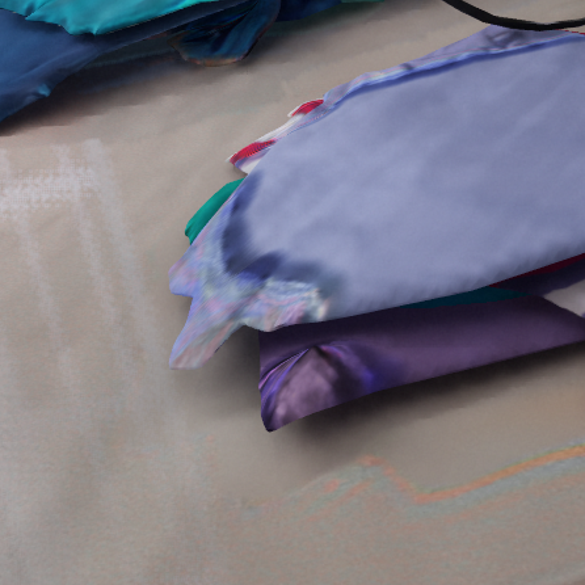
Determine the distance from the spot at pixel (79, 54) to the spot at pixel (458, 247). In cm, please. 47.0 cm
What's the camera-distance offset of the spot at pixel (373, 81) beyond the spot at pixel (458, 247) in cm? 19.8 cm
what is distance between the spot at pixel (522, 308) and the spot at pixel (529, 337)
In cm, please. 2.7 cm
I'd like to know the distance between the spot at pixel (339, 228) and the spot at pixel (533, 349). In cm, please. 12.8 cm
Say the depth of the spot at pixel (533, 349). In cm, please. 69.7 cm
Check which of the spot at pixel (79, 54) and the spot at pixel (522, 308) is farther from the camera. the spot at pixel (79, 54)
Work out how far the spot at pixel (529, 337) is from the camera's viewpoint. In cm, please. 70.2 cm
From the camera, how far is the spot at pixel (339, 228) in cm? 78.3 cm
